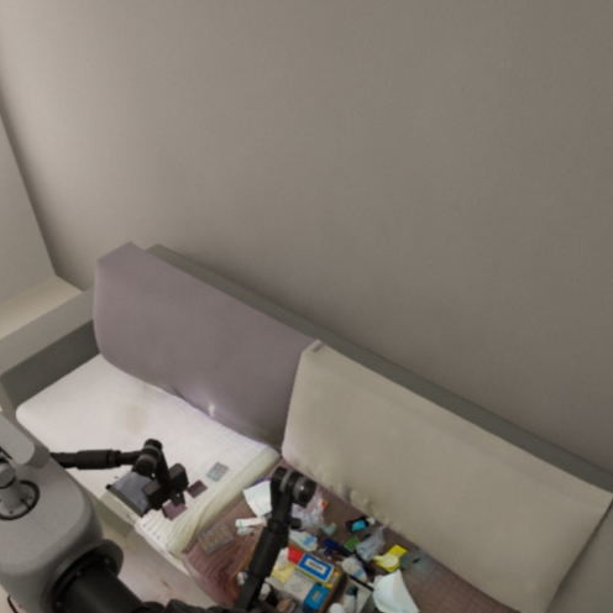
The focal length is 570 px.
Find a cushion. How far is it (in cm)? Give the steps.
Pixel: (503, 527)
Edge pixels: (289, 408), (576, 558)
Span in the image = sqrt((576 - 289)**2 + (558 - 408)**2) = 324 px
Actual span ~ 89.9 cm
Distance from the camera = focal length * actual span / span in the image = 570 * 89.9 / 324 = 158.2 cm
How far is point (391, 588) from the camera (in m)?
1.706
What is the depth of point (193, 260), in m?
2.502
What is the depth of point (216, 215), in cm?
222.3
